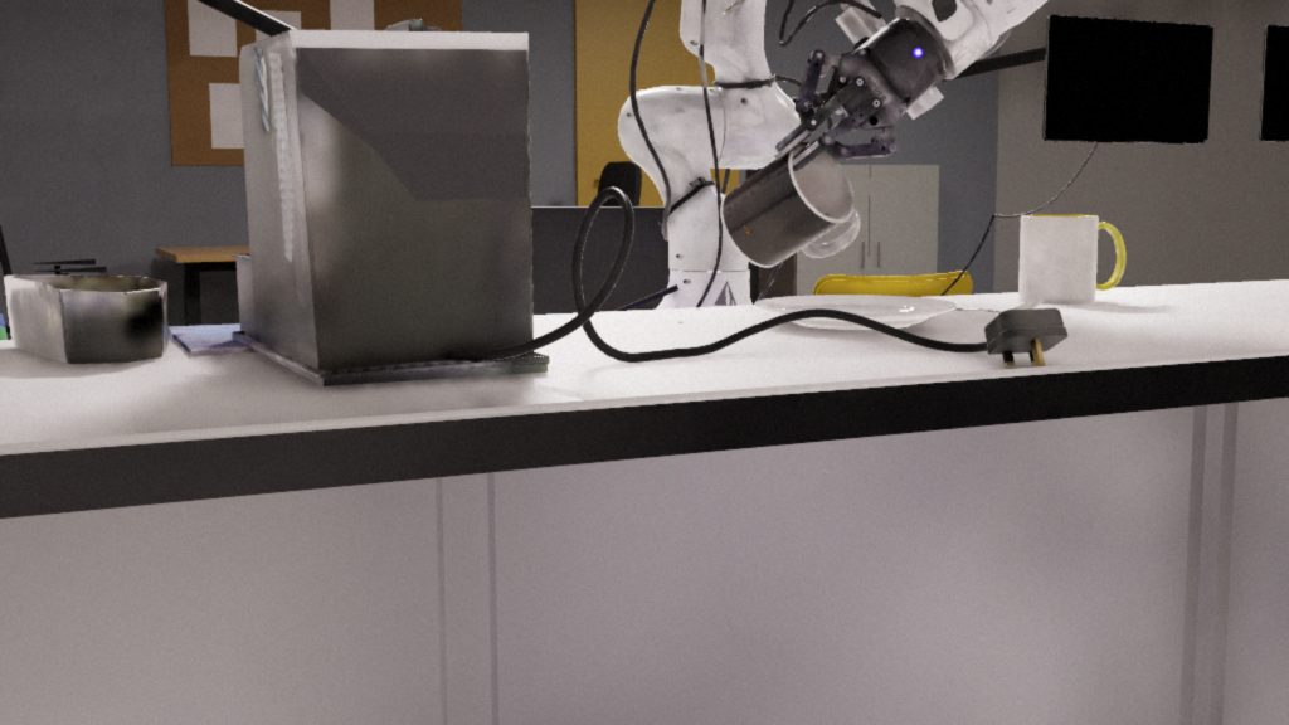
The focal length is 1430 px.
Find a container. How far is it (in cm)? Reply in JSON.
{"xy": [105, 317], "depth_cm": 108.1}
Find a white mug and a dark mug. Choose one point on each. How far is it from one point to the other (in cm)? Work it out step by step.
White mug: at (1047, 252), depth ≈ 154.7 cm
Dark mug: at (806, 194), depth ≈ 144.0 cm
Difference across the image ≈ 27.8 cm
Depth difference = 154.7 - 144.0 = 10.7 cm
Distance = √(difference across the image² + depth difference²) = √(27.8² + 10.7²) = 29.8 cm
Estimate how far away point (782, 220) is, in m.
1.37
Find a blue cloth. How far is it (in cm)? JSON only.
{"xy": [208, 341], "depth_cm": 118.5}
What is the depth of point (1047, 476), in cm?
104.2
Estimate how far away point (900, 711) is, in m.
1.01
